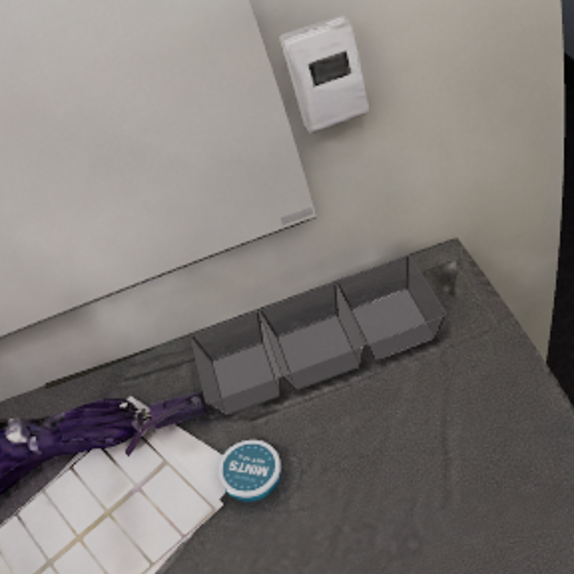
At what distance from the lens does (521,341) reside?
2.693ft

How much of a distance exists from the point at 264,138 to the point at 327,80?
0.356 feet

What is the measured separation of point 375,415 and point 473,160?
0.38 metres

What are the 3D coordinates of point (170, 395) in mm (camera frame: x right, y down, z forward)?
(-161, 151, 889)

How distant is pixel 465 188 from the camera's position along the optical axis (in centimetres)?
91.6

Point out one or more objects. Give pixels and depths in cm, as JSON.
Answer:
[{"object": "divided tray", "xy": [293, 327], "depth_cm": 91.6}, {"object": "white label sheets", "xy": [52, 561], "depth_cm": 73.6}]

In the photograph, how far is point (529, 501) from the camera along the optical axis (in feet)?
2.21

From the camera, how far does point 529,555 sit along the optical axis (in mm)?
630

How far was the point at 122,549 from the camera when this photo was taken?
732 millimetres

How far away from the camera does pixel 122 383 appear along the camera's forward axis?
92.4cm

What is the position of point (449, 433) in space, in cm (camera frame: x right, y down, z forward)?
(19.8, 17.0, 75.4)

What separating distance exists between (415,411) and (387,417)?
0.04 metres

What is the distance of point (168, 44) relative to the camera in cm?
66.9

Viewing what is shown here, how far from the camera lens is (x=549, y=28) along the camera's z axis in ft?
2.54
